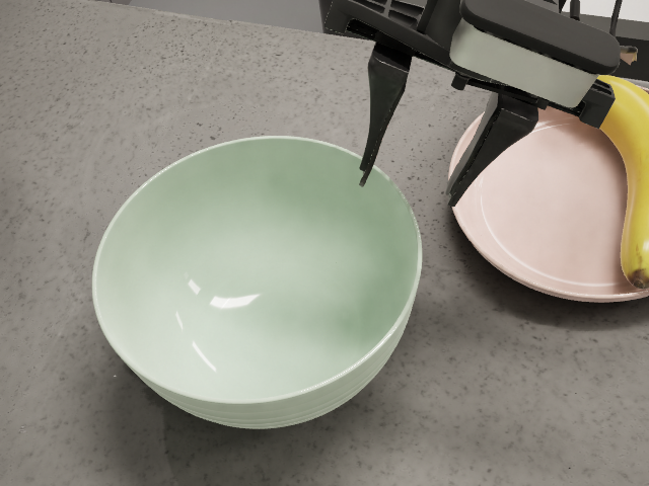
Query: In this picture, how far from the camera is the green bowl near [243, 237] in meters? Just the number.
Result: 0.711
Query: Depth-wise, which is further back, the spot at [409, 421] or the spot at [191, 39]?
Result: spot at [191, 39]
Query: What's the range from the camera to the spot at [500, 395] in meters? Just the number.
Result: 0.653
Query: Of the spot at [281, 92] and the spot at [606, 230], which is a longer way from the camera?
Result: spot at [281, 92]
